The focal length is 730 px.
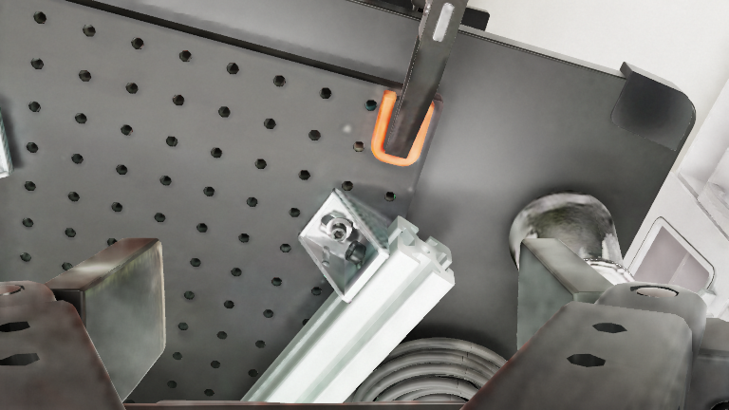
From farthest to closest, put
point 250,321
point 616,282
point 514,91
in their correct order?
point 250,321 → point 514,91 → point 616,282

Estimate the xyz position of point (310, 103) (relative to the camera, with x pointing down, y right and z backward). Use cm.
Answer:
(-5.5, -2.9, -39.4)

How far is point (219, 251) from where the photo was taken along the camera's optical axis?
1.443ft

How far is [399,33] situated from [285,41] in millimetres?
61

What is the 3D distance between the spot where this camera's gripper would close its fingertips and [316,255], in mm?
279

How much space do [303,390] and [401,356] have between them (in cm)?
7.3

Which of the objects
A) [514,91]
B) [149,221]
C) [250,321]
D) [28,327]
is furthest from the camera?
[250,321]

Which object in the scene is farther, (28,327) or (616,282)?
(616,282)

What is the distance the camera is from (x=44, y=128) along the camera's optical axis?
15.97 inches

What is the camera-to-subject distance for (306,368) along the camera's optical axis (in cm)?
42.8

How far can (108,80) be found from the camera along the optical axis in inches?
15.40

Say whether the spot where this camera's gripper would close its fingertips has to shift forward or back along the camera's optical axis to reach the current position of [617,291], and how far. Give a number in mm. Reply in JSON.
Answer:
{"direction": "back", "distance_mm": 53}

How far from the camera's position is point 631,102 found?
40.0cm

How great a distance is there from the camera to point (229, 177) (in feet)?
1.366

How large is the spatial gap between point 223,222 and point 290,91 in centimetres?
9.3

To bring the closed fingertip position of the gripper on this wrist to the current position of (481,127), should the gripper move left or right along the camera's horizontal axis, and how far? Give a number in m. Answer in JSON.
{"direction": "right", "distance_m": 0.071}

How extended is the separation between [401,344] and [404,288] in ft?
0.234

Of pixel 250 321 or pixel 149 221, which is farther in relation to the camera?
pixel 250 321

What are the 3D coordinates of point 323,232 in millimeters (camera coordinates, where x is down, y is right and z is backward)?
(16, -24, -428)

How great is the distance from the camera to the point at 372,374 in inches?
18.56

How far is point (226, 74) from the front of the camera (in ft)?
1.272

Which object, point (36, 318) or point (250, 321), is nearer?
point (36, 318)

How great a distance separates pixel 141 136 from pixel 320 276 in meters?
0.134

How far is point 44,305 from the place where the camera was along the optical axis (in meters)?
0.069

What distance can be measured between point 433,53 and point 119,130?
0.182 metres

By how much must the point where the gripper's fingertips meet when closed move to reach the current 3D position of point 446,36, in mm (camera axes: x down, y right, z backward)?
(-95, 44, -200)

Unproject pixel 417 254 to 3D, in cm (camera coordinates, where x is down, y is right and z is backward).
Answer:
(2.8, 2.9, -40.2)
